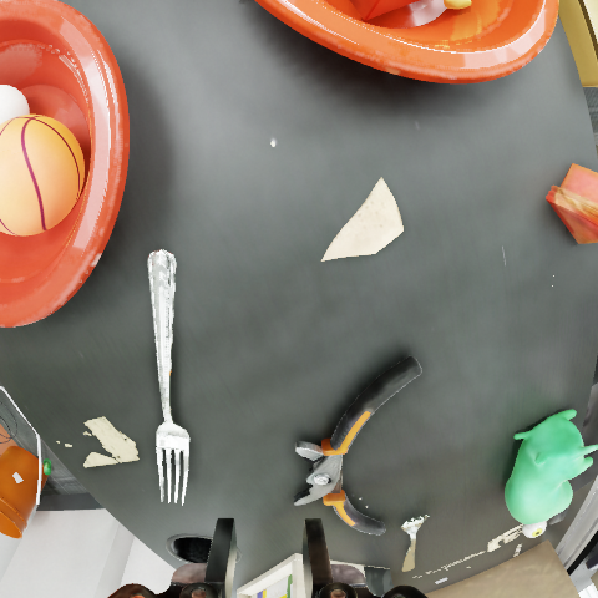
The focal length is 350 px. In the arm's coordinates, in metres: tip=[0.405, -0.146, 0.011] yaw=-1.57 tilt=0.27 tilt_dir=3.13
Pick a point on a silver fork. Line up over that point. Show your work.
Silver fork: at (171, 432)
Where the gripper would land: (270, 390)
Error right in the image ~ -0.072 m
Error up in the image ~ -0.040 m
Image right, in the arm's axes = (cos(yaw), sin(yaw)) = (cos(-1.57), sin(-1.57)) = (0.001, -1.000)
Image up, in the arm's axes = (-sin(yaw), cos(yaw)) = (1.000, 0.001)
Move = error right * image right + error up * image up = -0.072 * (0.001, -1.000) + (-0.040) * (1.000, 0.001) = (-0.040, 0.072) m
Target = tip + move = (0.405, -0.146) + (-0.040, 0.072) = (0.365, -0.074) m
Length of the move = sqrt((-0.040)**2 + 0.072**2) = 0.082 m
Already lined up (within 0.02 m)? 0.082 >= 0.02, so no
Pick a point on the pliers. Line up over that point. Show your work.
Pliers: at (330, 487)
Where the gripper would land: (270, 390)
Error right in the image ~ 0.048 m
Error up in the image ~ -0.089 m
Image right, in the arm's axes = (cos(yaw), sin(yaw)) = (cos(-1.57), sin(-1.57)) = (0.001, -1.000)
Image up, in the arm's axes = (-sin(yaw), cos(yaw)) = (1.000, 0.001)
Move = error right * image right + error up * image up = 0.048 * (0.001, -1.000) + (-0.089) * (1.000, 0.001) = (-0.089, -0.048) m
Target = tip + move = (0.405, -0.146) + (-0.089, -0.048) = (0.316, -0.194) m
Length of the move = sqrt((-0.089)**2 + (-0.048)**2) = 0.101 m
Already lined up (within 0.02 m)? 0.101 >= 0.02, so no
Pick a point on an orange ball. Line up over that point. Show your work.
Orange ball: at (31, 162)
Where the gripper would land: (270, 390)
Error right in the image ~ -0.101 m
Error up in the image ~ 0.148 m
Image right, in the arm's axes = (cos(yaw), sin(yaw)) = (cos(-1.57), sin(-1.57)) = (0.001, -1.000)
Image up, in the arm's axes = (-sin(yaw), cos(yaw)) = (1.000, 0.001)
Move = error right * image right + error up * image up = -0.101 * (0.001, -1.000) + 0.148 * (1.000, 0.001) = (0.148, 0.101) m
Target = tip + move = (0.405, -0.146) + (0.148, 0.101) = (0.553, -0.045) m
Length of the move = sqrt(0.148**2 + 0.101**2) = 0.179 m
Already lined up (within 0.02 m)? 0.179 >= 0.02, so no
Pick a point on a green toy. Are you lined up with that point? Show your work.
Green toy: at (532, 505)
Where the gripper would land: (270, 390)
Error right in the image ~ 0.239 m
Error up in the image ~ -0.116 m
Image right, in the arm's axes = (cos(yaw), sin(yaw)) = (cos(-1.57), sin(-1.57)) = (0.001, -1.000)
Image up, in the arm's axes = (-sin(yaw), cos(yaw)) = (1.000, 0.001)
Move = error right * image right + error up * image up = 0.239 * (0.001, -1.000) + (-0.116) * (1.000, 0.001) = (-0.116, -0.239) m
Target = tip + move = (0.405, -0.146) + (-0.116, -0.239) = (0.289, -0.385) m
Length of the move = sqrt((-0.116)**2 + (-0.239)**2) = 0.266 m
Lined up (within 0.02 m)? 0.266 >= 0.02, so no
